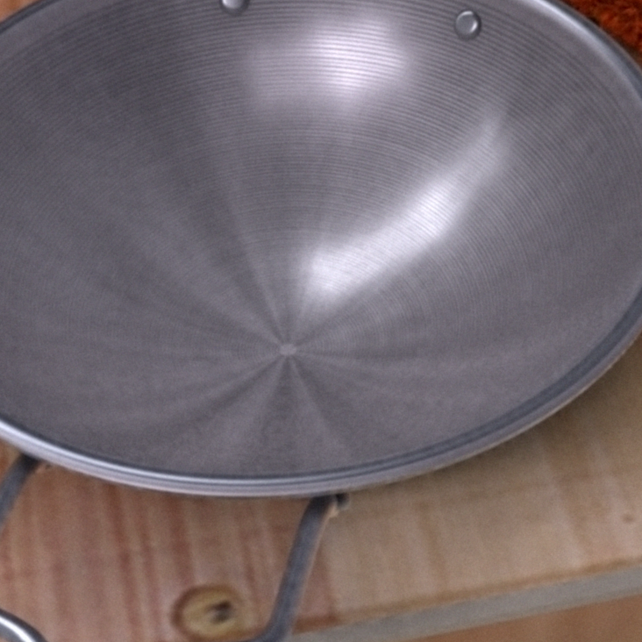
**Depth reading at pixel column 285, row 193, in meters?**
It's 0.306 metres away.

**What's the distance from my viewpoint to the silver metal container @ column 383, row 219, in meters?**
Approximately 0.302 metres.

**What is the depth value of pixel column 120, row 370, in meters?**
The camera is 0.285 metres from pixel column 120, row 370.

